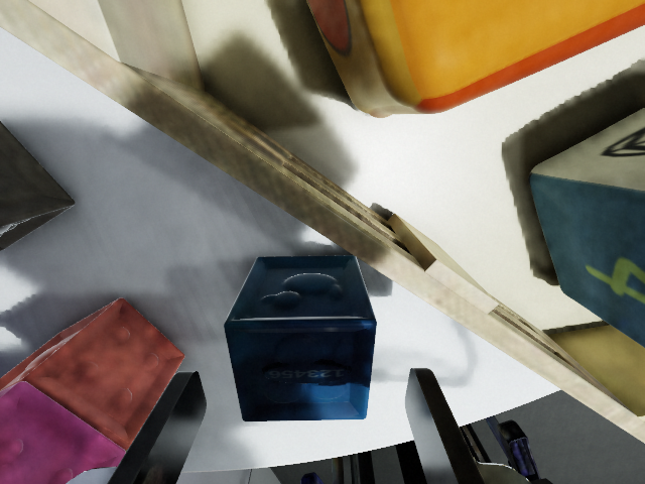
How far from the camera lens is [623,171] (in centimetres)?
8.0

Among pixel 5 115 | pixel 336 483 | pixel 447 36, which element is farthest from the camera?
pixel 336 483

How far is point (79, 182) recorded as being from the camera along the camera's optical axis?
0.393 feet

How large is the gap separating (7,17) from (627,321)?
211 millimetres

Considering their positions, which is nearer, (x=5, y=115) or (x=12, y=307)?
(x=5, y=115)

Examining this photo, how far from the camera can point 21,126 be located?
0.110 m

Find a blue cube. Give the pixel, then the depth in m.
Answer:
[280,317], 0.095 m

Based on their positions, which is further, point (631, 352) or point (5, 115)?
point (631, 352)

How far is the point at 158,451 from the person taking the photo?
67 millimetres

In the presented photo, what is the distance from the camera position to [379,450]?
1.495 meters

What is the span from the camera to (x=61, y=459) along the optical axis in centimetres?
9.8

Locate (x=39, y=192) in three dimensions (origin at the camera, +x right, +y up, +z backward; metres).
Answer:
(-0.126, 0.022, -0.113)

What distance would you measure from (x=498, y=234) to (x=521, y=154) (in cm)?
3.8

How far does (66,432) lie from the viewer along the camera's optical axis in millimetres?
101

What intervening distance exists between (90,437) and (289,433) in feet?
0.446

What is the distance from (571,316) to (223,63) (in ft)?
0.735

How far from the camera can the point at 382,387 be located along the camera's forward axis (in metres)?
0.179

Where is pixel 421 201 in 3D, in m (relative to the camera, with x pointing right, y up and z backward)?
(0.047, 0.020, -0.121)
